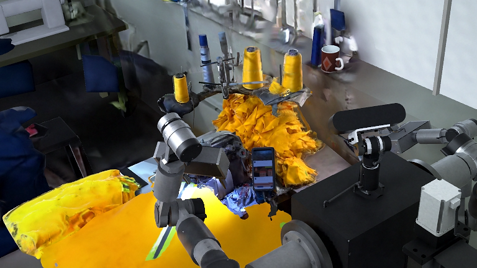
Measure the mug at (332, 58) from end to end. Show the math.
True size ≈ 11.3 cm
Edge pixels: (332, 45), (332, 71)
Apparent size = 71 − 45 = 26 px
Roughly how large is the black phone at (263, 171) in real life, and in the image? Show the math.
True size ≈ 15.7 cm
Edge pixels: (262, 147), (264, 191)
Apparent size = √((264 − 262)² + (191 − 147)²) = 44 px
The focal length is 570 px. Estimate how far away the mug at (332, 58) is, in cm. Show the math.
Depth = focal length × true size ÷ apparent size = 570 × 11.3 ÷ 26 = 247.7 cm
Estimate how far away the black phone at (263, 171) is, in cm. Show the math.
Depth = focal length × true size ÷ apparent size = 570 × 15.7 ÷ 44 = 203.4 cm
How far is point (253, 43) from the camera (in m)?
2.734
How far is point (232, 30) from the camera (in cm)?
285.3
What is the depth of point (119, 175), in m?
2.215
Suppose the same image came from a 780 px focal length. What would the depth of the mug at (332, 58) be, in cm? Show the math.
Depth = focal length × true size ÷ apparent size = 780 × 11.3 ÷ 26 = 339.0 cm
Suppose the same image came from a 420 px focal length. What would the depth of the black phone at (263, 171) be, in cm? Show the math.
Depth = focal length × true size ÷ apparent size = 420 × 15.7 ÷ 44 = 149.9 cm
